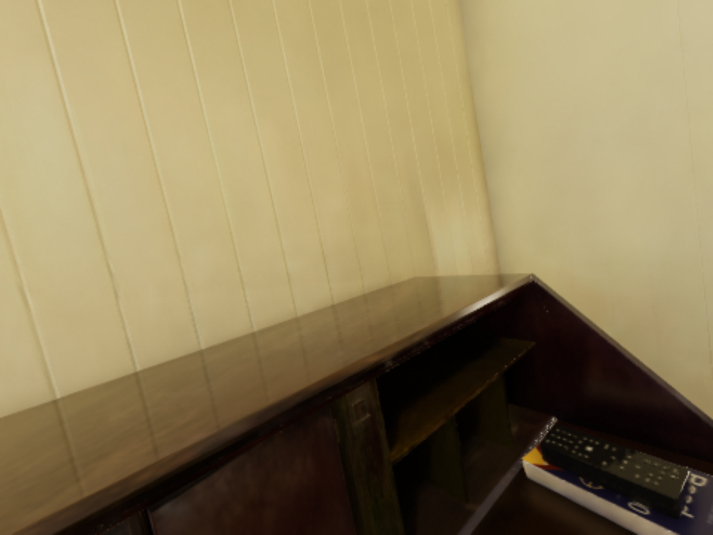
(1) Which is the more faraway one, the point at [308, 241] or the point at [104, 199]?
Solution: point at [308, 241]
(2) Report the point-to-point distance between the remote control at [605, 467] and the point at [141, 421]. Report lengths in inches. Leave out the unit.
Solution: 19.3
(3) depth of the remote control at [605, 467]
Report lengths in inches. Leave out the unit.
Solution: 15.0
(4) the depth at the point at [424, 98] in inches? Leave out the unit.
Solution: 34.1
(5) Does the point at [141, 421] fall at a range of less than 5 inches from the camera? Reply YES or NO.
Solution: NO
